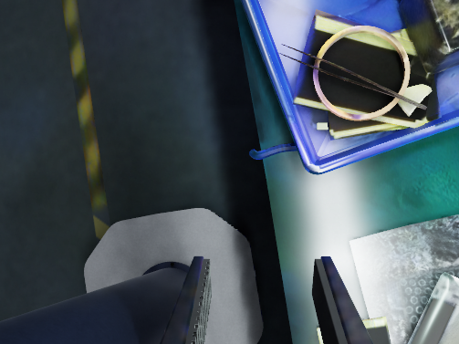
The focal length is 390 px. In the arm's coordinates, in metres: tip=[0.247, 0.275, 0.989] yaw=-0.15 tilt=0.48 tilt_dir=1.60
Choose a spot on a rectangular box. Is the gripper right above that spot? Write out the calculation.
Rectangular box: pixel (438, 48)
Spot straight below the gripper: (282, 236)
Error right in the picture ≈ 0.136 m
Error up in the picture ≈ 0.170 m
Picture right, in the arm's axes = (cos(yaw), sin(yaw)) = (cos(-0.15), sin(-0.15)) = (0.989, -0.149)
Picture up, in the arm's axes = (-sin(yaw), cos(yaw)) = (0.149, 0.989)
Move = error right * picture right + error up * picture up = 0.136 * (0.989, -0.149) + 0.170 * (0.149, 0.989) = (0.160, 0.148) m
Goal = tip + move = (0.247, 0.275) + (0.160, 0.148) = (0.407, 0.423) m
Distance to move = sqrt(0.160^2 + 0.148^2) = 0.218 m
Lined up (within 0.02 m)? 0.218 >= 0.02, so no
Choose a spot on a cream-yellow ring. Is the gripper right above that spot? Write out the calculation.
Cream-yellow ring: pixel (353, 30)
Spot straight below the gripper: (282, 236)
Error right in the picture ≈ 0.072 m
Error up in the picture ≈ 0.201 m
Picture right, in the arm's axes = (cos(yaw), sin(yaw)) = (cos(-0.15), sin(-0.15)) = (0.989, -0.149)
Picture up, in the arm's axes = (-sin(yaw), cos(yaw)) = (0.149, 0.989)
Move = error right * picture right + error up * picture up = 0.072 * (0.989, -0.149) + 0.201 * (0.149, 0.989) = (0.101, 0.188) m
Goal = tip + move = (0.247, 0.275) + (0.101, 0.188) = (0.348, 0.463) m
Distance to move = sqrt(0.101^2 + 0.188^2) = 0.213 m
Lined up (within 0.02 m)? 0.213 >= 0.02, so no
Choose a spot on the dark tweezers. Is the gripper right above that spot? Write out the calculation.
Dark tweezers: pixel (414, 103)
Spot straight below the gripper: (282, 236)
Error right in the picture ≈ 0.122 m
Error up in the picture ≈ 0.131 m
Picture right, in the arm's axes = (cos(yaw), sin(yaw)) = (cos(-0.15), sin(-0.15)) = (0.989, -0.149)
Picture up, in the arm's axes = (-sin(yaw), cos(yaw)) = (0.149, 0.989)
Move = error right * picture right + error up * picture up = 0.122 * (0.989, -0.149) + 0.131 * (0.149, 0.989) = (0.140, 0.111) m
Goal = tip + move = (0.247, 0.275) + (0.140, 0.111) = (0.387, 0.386) m
Distance to move = sqrt(0.140^2 + 0.111^2) = 0.179 m
Lined up (within 0.02 m)? 0.179 >= 0.02, so no
